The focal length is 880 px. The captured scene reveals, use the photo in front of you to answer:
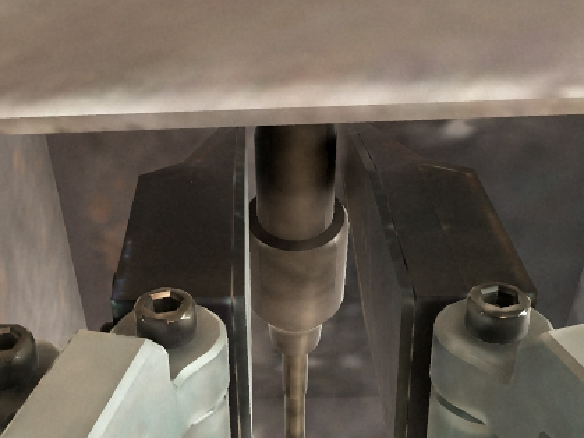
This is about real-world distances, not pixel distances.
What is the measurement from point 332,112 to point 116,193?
0.293 feet

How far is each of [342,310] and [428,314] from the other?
0.366ft

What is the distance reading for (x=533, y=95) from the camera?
0.287 ft

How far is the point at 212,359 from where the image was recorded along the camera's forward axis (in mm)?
72

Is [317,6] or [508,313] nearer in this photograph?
[508,313]

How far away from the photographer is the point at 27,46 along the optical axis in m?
0.10

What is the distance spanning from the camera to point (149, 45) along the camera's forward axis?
0.10 meters

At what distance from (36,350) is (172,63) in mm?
36

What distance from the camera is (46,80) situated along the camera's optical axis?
9.1 cm

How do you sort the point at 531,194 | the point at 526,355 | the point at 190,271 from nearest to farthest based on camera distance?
1. the point at 526,355
2. the point at 190,271
3. the point at 531,194

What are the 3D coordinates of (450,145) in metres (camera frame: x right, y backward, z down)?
(0.029, -0.164, -0.013)

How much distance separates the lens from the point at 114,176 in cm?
16.5

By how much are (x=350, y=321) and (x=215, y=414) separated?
123mm

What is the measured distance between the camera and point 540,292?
0.19 metres

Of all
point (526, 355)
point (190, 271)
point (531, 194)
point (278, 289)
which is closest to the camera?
point (526, 355)

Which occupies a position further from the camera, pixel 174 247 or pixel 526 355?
pixel 174 247

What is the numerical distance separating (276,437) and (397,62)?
132mm

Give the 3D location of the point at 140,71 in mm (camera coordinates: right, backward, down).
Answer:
(-16, -92, -15)

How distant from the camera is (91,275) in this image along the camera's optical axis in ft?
0.60

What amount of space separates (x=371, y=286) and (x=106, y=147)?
0.07 meters

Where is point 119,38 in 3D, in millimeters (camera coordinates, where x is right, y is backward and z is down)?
(-19, -97, -20)

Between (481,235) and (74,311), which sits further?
(74,311)

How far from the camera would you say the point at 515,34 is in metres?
0.10
